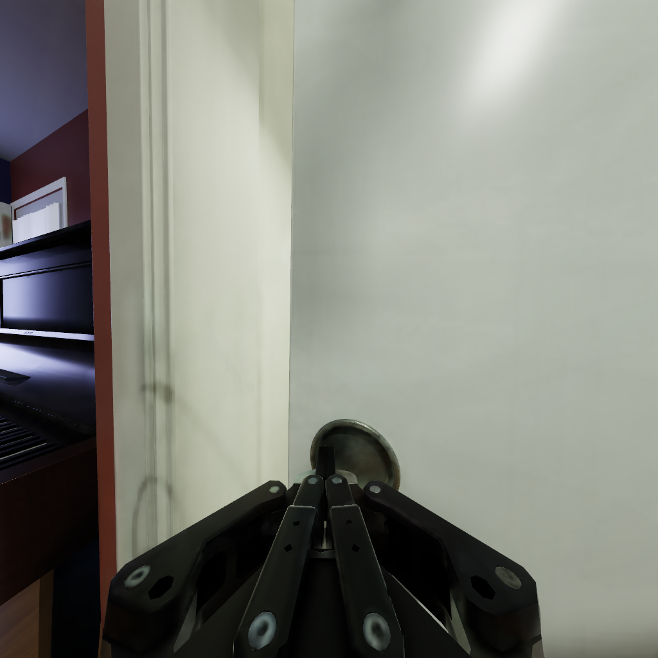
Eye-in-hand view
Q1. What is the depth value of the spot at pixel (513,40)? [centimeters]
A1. approx. 9.7 cm

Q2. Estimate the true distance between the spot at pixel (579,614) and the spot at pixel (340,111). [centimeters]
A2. approx. 30.9 cm

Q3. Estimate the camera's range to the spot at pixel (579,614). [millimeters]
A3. approx. 94 mm

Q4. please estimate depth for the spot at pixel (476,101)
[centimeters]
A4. approx. 10.3 cm

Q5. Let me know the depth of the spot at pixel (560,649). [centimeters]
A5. approx. 9.7 cm

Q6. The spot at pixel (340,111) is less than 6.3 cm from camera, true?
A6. no

